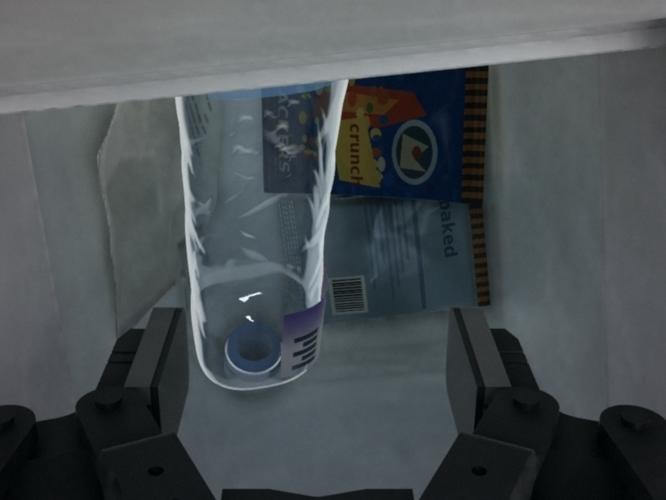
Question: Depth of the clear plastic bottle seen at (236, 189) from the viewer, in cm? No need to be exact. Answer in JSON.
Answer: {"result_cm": 32}

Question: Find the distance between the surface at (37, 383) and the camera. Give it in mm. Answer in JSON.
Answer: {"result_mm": 241}

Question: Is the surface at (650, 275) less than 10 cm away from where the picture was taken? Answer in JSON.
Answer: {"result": false}

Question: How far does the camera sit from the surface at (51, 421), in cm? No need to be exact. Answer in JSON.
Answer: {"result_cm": 18}

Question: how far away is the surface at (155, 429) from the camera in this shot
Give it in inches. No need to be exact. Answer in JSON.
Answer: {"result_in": 7}

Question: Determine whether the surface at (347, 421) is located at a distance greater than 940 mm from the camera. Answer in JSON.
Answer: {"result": false}

